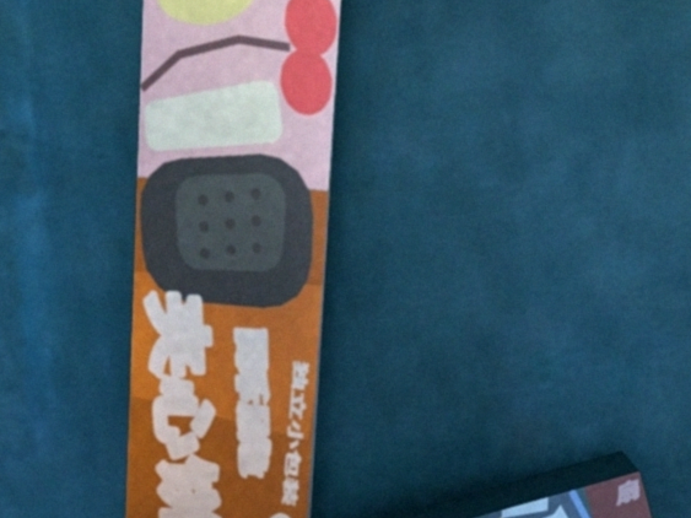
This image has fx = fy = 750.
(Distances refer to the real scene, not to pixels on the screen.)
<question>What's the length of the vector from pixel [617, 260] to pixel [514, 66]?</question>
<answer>73 millimeters.</answer>
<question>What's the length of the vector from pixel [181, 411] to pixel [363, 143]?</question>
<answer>102 millimeters.</answer>
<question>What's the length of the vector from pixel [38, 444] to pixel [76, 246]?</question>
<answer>71 millimeters.</answer>
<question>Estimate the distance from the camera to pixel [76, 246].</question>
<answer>252 millimeters.</answer>
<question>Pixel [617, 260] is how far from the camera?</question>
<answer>247 millimeters.</answer>
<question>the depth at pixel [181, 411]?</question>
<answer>209 millimeters.</answer>
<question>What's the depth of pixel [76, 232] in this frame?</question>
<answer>251 millimeters.</answer>
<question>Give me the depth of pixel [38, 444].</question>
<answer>261 millimeters.</answer>
